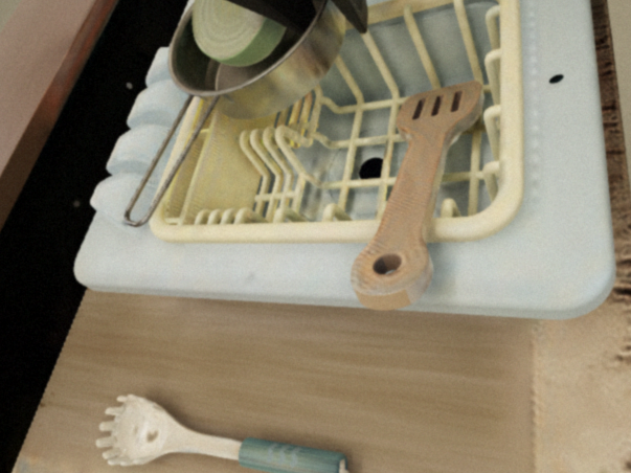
Between the yellow dish rack seen at x=224, y=155 and the brown wooden slotted spatula seen at x=430, y=113, what's closest to the camera? -> The closer one is the brown wooden slotted spatula.
So how far away from us is the spaghetti spoon seen at x=151, y=436 in this picture? [centimetres] -> 29.6 cm from the camera.
Of the surface at x=546, y=214 and the surface at x=126, y=429, which lies nearer to the camera? -> The surface at x=546, y=214 is closer to the camera.
